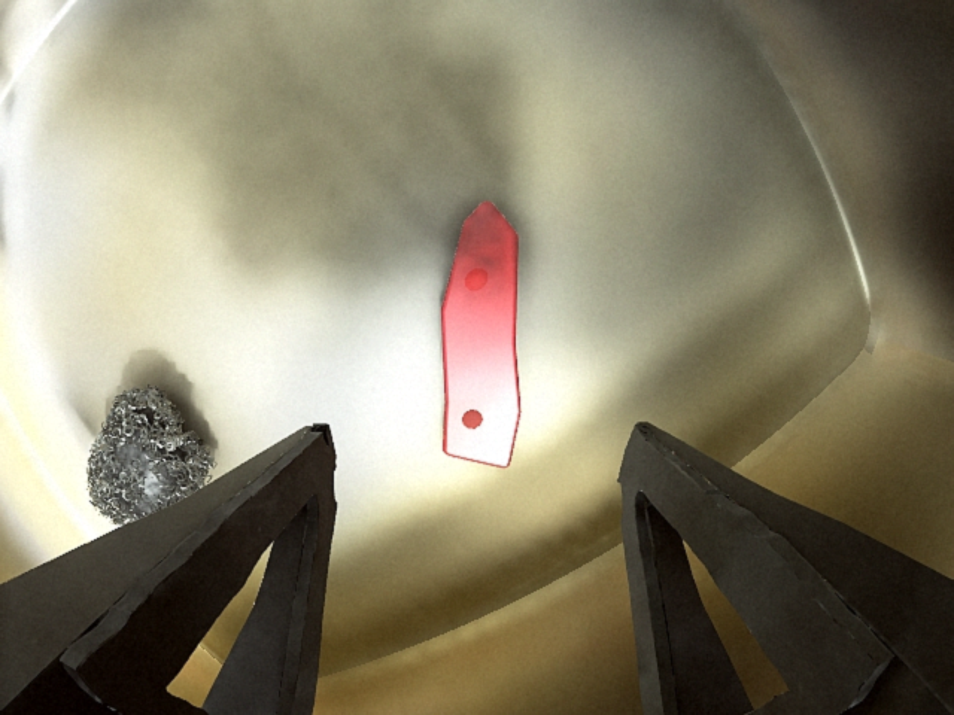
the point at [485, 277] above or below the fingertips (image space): above
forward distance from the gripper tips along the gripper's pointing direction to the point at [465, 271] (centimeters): 8
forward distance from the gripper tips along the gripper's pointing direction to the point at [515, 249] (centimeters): 8
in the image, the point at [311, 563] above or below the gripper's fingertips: below
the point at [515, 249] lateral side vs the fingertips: right
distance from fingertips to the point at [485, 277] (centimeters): 8
